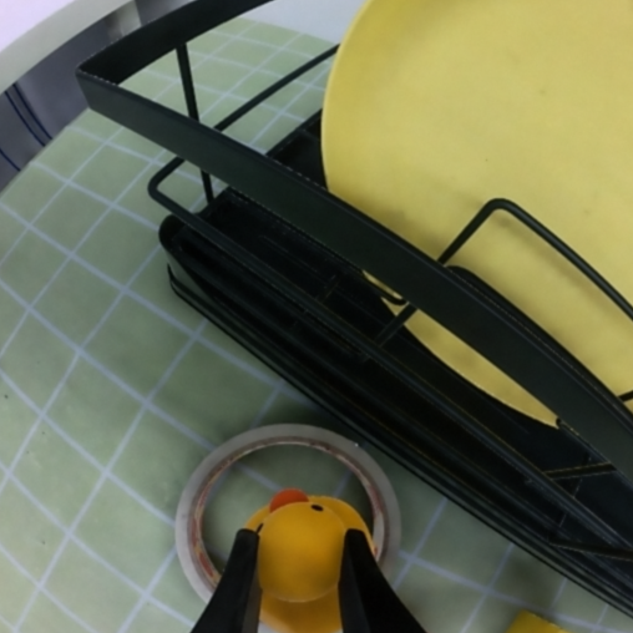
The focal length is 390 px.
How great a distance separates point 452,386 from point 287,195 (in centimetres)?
13.7

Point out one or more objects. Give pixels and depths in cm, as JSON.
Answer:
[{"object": "black dish rack", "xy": [497, 320], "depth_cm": 5.3}]

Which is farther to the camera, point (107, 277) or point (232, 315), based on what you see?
point (107, 277)

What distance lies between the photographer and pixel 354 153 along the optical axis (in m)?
0.13

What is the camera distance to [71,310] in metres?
0.18

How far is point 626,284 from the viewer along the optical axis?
100mm

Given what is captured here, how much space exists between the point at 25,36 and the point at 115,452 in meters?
0.32

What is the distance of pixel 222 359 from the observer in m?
0.18

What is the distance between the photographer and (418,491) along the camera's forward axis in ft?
0.54

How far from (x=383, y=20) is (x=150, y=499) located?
0.19 meters

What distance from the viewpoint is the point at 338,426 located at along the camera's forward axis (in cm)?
17.2

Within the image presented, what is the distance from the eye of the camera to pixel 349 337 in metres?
0.11

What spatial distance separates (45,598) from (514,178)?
0.27m

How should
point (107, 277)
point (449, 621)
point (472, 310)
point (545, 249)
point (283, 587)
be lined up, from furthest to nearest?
point (107, 277), point (449, 621), point (545, 249), point (283, 587), point (472, 310)

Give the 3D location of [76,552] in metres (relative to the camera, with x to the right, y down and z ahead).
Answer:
(-0.112, 0.112, 0.136)

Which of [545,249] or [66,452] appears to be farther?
[66,452]

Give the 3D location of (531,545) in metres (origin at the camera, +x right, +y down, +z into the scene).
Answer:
(0.104, 0.106, 0.144)

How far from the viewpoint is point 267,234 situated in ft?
0.62
